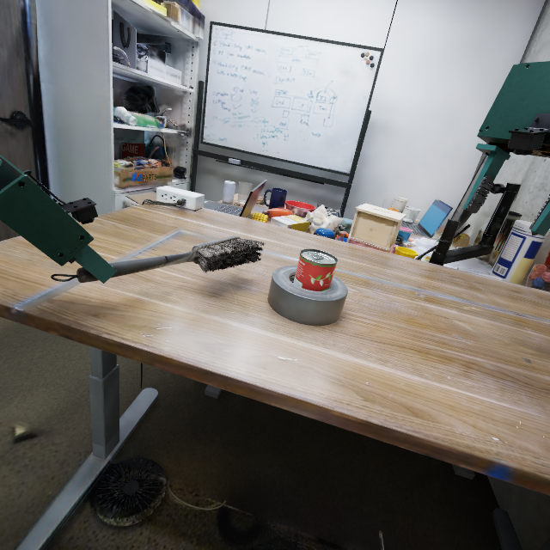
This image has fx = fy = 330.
(1) Looking at this photo, what's the depth of the wooden box located at column 368, row 221? Tell me briefly.
Solution: I'd estimate 111.1 cm.
(2) whats closer to the camera the brush located at column 205, row 255 or the black disc located at column 137, row 487
Tell me briefly.
Solution: The brush sits closer.
(3) Tell me how far into the scene the duct tape roll located at column 297, row 310 sits, measured from the camera. Tell me briefly.
Solution: Roughly 54.9 cm from the viewpoint.
(4) The brush located at column 205, row 255 and the point at column 196, row 299: distance? Tell me briefly.
Solution: About 8.4 cm, straight-line.
(5) The black disc located at column 137, row 487 from the point at column 137, row 544, distance? Tell me briefly.
Solution: I get 15.6 cm.
